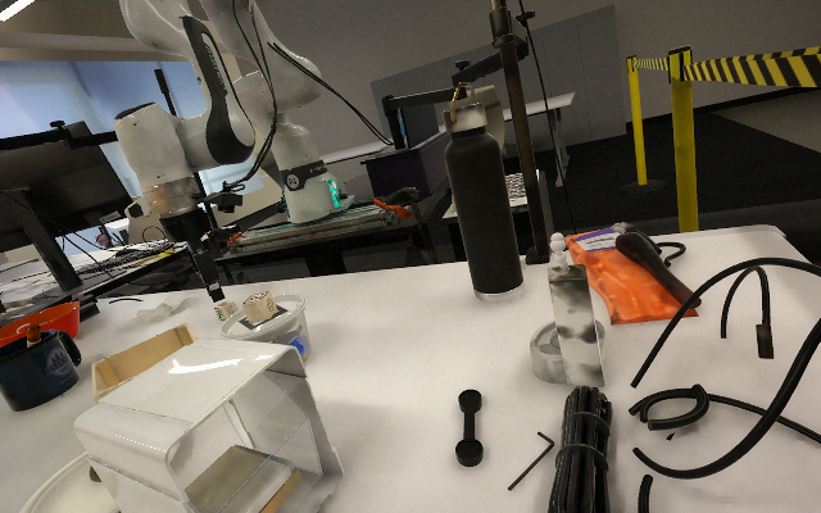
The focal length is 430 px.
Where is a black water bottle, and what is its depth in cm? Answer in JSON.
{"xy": [500, 277], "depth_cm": 59.2}
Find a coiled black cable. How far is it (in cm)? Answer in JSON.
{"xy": [586, 491], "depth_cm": 26.0}
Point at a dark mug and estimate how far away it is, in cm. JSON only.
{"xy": [41, 385], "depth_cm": 67.7}
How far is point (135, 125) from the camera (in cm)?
68.6
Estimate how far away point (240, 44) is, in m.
0.967
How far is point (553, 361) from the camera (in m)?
0.413
